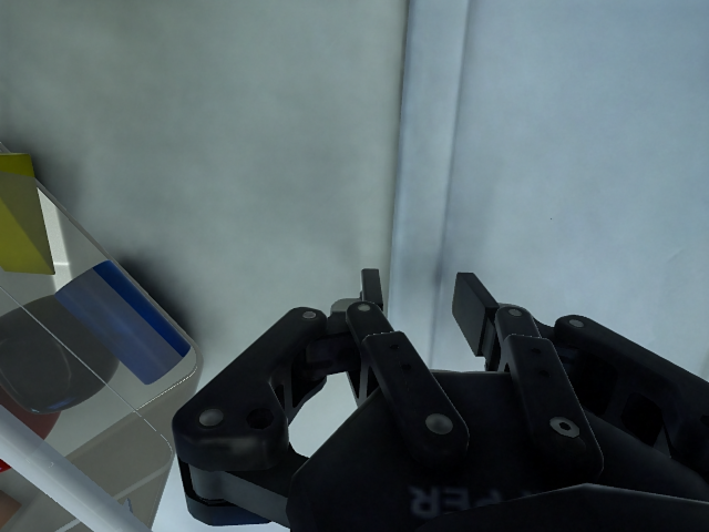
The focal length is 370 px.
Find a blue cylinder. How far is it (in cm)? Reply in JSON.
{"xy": [115, 272], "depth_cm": 18.5}
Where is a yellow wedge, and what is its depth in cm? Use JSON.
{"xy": [18, 162], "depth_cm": 17.2}
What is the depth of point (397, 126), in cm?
17.6
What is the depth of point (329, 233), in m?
0.194
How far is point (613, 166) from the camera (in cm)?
17.4
